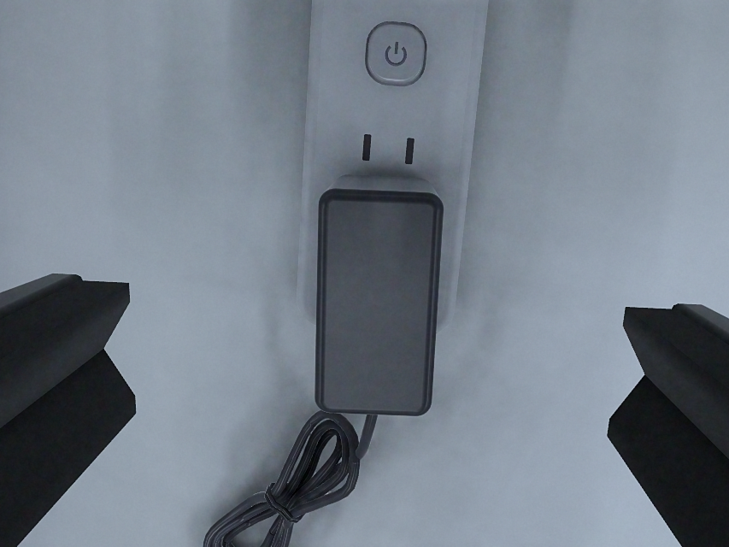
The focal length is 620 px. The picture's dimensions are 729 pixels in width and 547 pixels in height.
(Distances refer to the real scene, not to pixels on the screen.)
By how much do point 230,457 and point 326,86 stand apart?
0.479 feet

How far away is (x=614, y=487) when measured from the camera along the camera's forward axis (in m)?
0.238

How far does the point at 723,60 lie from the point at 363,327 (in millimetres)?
159

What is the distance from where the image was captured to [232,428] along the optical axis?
23.9 cm

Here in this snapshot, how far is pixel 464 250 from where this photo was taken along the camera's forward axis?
22.1 cm

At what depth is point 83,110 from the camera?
0.216 m

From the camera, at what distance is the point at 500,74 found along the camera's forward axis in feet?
0.682

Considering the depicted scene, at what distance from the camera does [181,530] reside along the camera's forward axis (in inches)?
9.83

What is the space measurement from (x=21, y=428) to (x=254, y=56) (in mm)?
163

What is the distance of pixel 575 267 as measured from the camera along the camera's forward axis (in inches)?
8.68

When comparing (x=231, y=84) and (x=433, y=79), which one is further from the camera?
(x=231, y=84)

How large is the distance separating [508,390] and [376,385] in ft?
0.321

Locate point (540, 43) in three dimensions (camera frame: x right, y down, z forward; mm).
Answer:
(59, -77, 205)

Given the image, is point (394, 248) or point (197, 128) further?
point (197, 128)

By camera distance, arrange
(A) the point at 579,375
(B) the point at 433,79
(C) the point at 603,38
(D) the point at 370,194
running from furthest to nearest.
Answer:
(A) the point at 579,375 → (C) the point at 603,38 → (B) the point at 433,79 → (D) the point at 370,194

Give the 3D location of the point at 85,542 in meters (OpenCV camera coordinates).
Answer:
(-0.111, 0.108, 0.252)

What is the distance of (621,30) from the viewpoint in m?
0.203
